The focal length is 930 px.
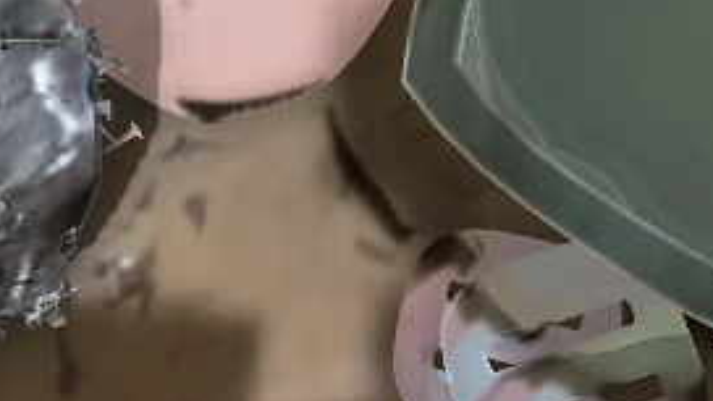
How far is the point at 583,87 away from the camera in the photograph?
177 mm

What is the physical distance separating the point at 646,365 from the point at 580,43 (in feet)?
0.199

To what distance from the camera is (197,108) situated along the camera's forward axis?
0.570 ft

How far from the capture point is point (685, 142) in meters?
0.177

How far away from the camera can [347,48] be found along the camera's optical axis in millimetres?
178

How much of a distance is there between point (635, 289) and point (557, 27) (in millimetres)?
51

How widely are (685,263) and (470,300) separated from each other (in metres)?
0.079

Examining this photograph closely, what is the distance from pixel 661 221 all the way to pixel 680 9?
4.0cm

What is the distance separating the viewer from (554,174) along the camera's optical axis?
0.294ft

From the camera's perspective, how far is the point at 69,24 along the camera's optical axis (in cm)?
14.9

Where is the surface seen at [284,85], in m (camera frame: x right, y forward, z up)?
(-0.014, 0.176, 0.022)

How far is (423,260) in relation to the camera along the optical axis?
0.173m

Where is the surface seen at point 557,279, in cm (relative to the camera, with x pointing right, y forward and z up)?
(3.6, 16.9, -1.4)

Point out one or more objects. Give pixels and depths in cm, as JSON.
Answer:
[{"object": "pink slotted plate", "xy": [436, 268], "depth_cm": 17.3}]

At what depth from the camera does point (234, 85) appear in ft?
0.574
